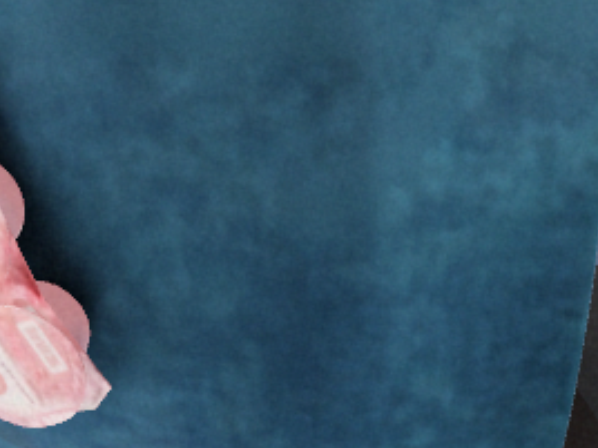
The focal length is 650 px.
- Which lies at a shorter distance from the camera: pixel column 217, row 402 or pixel column 139, row 90?
A. pixel column 139, row 90
B. pixel column 217, row 402
- A
- How far does the camera sit from pixel column 487, row 384?
A. 34 centimetres
B. 67 centimetres
- A
- please estimate depth for pixel column 335, row 47
A. 6 centimetres
B. 13 centimetres
C. 28 centimetres
- C
- Depth estimate for pixel column 364, row 5, please.
A. 28 centimetres
B. 18 centimetres
C. 12 centimetres
- A
